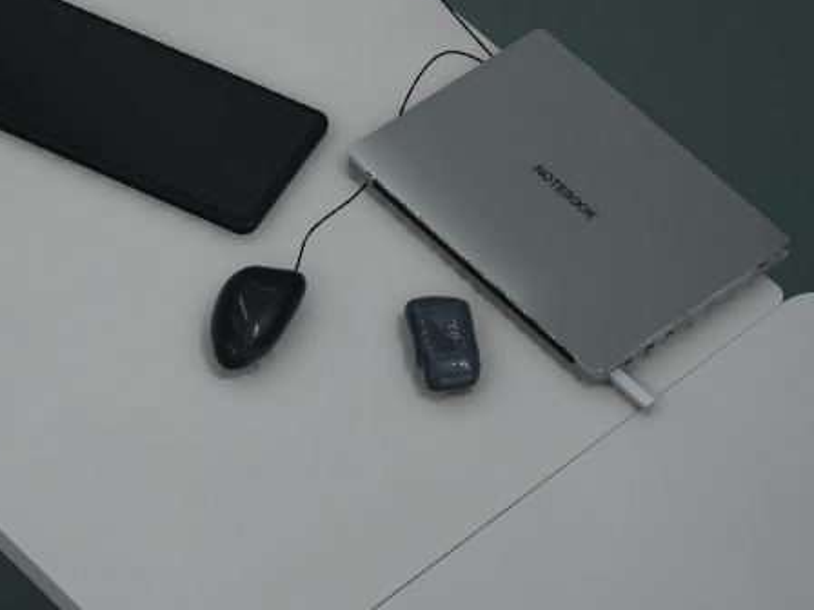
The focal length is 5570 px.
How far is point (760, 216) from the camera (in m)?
4.233
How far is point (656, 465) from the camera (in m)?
4.097
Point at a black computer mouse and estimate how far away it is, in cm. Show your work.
Position in the image: (248, 325)
Edges: (218, 295), (285, 333)
Apparent span = sqrt((285 - 218)**2 + (333 - 295)**2) = 77 px
Actual span ~ 5.9 cm
Distance = focal length * actual span / apparent span = 5570 * 5.9 / 77 = 426.8 cm
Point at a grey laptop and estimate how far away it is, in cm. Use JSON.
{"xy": [571, 264], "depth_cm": 420.1}
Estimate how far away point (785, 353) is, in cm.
416.9
